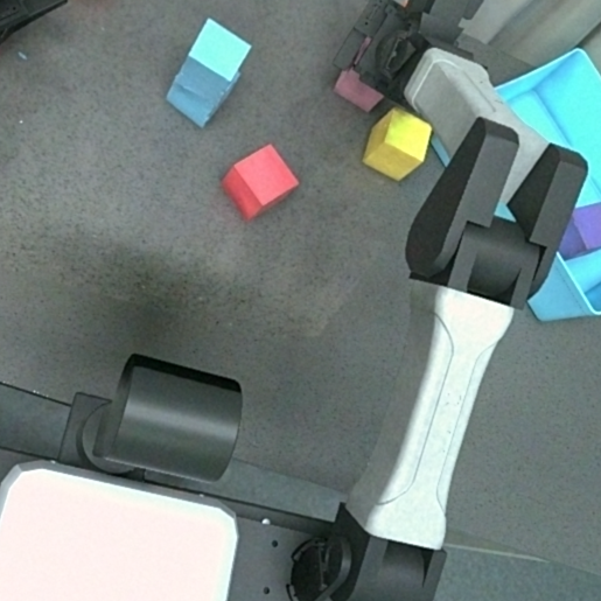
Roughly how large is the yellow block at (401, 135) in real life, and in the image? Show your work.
True size ~ 8.6 cm
Edges: (383, 173), (412, 115)
Apparent size = sqrt((412 - 383)**2 + (173 - 115)**2) = 65 px
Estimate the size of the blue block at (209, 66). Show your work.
True size ~ 8.3 cm
Edges: (194, 94), (229, 32)
Apparent size = sqrt((229 - 194)**2 + (94 - 32)**2) = 71 px
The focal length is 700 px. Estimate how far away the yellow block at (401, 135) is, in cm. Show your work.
Depth = focal length * true size / apparent size = 700 * 8.6 / 65 = 92.6 cm
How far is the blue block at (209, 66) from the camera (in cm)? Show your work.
Depth = focal length * true size / apparent size = 700 * 8.3 / 71 = 81.8 cm
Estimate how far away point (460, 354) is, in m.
0.522
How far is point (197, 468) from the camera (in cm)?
37.6
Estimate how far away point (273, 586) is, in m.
0.628
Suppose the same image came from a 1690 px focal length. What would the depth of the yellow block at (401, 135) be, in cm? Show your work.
Depth = focal length * true size / apparent size = 1690 * 8.6 / 65 = 223.6 cm
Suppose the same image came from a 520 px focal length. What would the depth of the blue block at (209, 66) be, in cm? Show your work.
Depth = focal length * true size / apparent size = 520 * 8.3 / 71 = 60.8 cm
